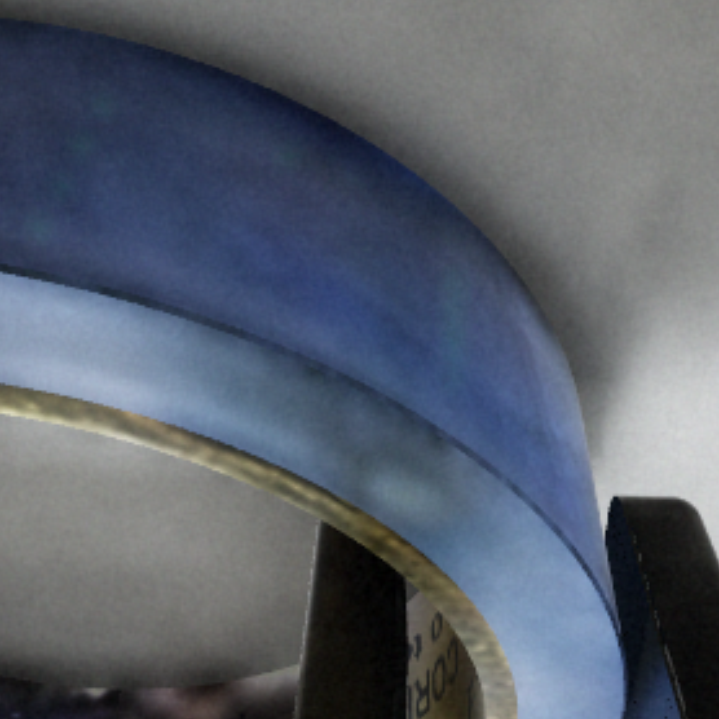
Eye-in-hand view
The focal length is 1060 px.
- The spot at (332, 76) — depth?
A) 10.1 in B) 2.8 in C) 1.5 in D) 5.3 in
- B
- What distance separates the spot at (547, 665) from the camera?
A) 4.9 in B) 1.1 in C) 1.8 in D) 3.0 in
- D
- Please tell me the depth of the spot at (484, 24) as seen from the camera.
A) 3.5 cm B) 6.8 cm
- B
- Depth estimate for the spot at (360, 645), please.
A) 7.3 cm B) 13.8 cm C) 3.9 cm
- A
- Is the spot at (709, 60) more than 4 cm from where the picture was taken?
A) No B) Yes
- B
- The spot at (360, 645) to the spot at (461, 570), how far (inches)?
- 0.4 in.
